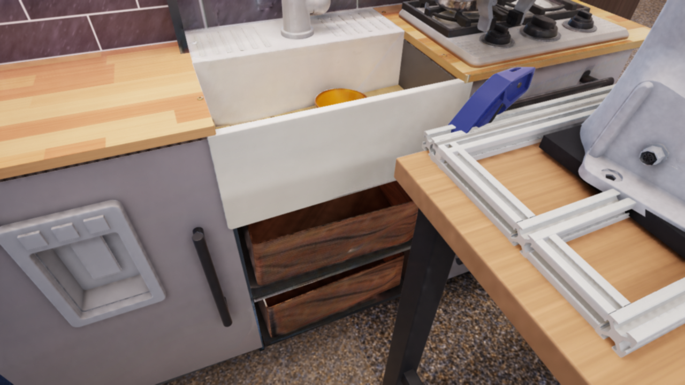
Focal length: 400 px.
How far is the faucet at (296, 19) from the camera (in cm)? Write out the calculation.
Actual size ~ 4.0 cm
Opposite edges: (283, 19), (310, 19)
Size in the image = 310 - 283 = 27 px
Distance from the camera = focal length * actual size / size in the image = 400 * 4.0 / 27 = 59.3 cm
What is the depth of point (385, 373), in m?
0.660
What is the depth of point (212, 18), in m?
0.608
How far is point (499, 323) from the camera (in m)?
0.836
